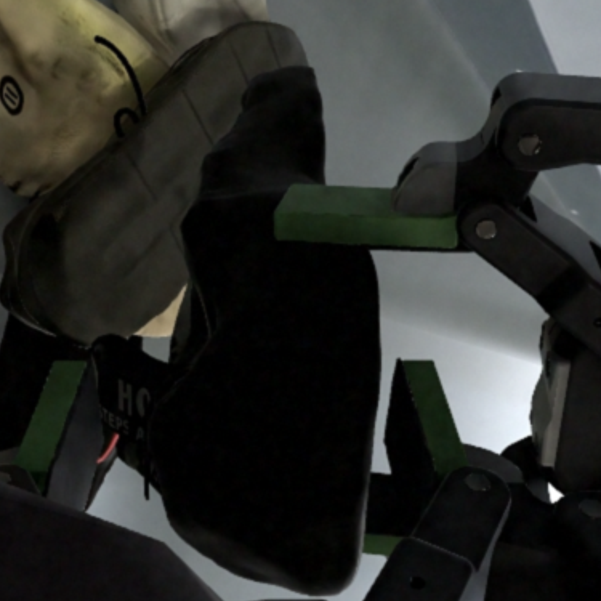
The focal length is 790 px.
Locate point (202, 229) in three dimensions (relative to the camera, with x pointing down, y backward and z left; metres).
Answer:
(-0.017, -0.190, 0.024)

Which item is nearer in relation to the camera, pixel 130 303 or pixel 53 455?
pixel 53 455

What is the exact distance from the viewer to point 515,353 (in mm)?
1591

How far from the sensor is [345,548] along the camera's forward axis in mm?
158

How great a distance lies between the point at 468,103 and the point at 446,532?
0.965m

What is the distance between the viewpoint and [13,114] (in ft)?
1.285

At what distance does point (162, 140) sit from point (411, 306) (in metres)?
0.657

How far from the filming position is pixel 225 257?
0.593 ft

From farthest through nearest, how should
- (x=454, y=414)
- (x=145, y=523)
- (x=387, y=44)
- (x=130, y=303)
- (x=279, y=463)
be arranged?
(x=454, y=414)
(x=387, y=44)
(x=145, y=523)
(x=130, y=303)
(x=279, y=463)

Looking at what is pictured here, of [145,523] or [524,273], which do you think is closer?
[524,273]

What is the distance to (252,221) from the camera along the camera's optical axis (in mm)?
186

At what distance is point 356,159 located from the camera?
2.633 feet

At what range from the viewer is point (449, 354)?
123.1 centimetres

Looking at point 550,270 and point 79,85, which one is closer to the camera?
point 550,270

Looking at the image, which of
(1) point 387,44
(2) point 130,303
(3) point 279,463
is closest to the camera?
(3) point 279,463

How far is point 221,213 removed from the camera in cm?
19.2

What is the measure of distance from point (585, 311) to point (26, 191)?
324mm

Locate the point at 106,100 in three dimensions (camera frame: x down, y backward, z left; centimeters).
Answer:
(-11.3, -43.9, 10.9)

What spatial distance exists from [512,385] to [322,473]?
155.5 centimetres

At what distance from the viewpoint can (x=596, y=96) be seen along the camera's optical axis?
0.154 m

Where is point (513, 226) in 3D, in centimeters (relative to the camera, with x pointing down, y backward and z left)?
(-1.5, -16.2, -4.3)

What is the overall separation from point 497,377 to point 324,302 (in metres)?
1.418
